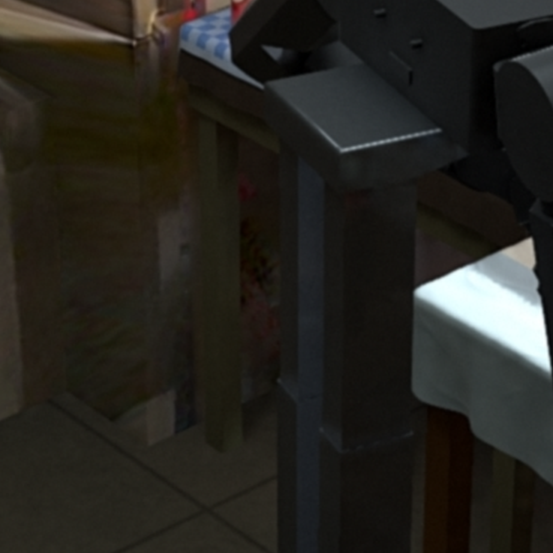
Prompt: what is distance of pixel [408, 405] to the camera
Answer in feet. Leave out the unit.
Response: 7.7

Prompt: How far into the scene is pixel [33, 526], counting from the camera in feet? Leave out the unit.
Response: 12.5

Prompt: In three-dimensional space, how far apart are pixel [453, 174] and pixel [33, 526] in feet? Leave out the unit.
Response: 4.2

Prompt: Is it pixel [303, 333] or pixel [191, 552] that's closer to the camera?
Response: pixel [303, 333]

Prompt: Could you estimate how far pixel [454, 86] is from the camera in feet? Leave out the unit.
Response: 7.1

